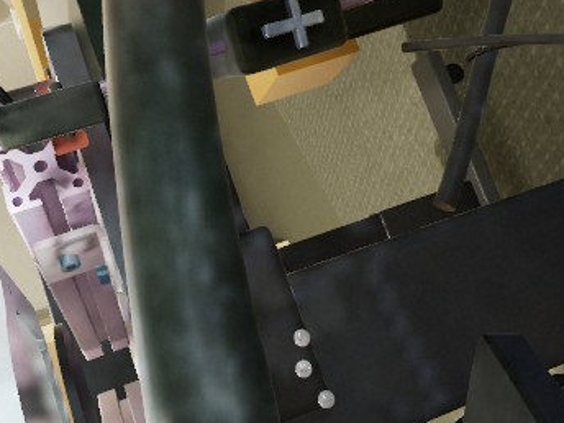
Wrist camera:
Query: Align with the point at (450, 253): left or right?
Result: right
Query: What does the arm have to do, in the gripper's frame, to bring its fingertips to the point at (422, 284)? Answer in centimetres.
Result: 9.9 right / 8.9 down / 15.7 forward
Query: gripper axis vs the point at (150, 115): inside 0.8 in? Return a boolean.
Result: false
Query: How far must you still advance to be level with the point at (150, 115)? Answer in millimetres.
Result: 16
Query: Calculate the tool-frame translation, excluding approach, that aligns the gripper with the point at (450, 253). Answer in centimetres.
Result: 11.3 right / 7.8 down
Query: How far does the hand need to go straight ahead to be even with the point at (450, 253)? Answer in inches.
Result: 6.5
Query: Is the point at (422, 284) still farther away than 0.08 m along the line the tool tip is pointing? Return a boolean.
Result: true
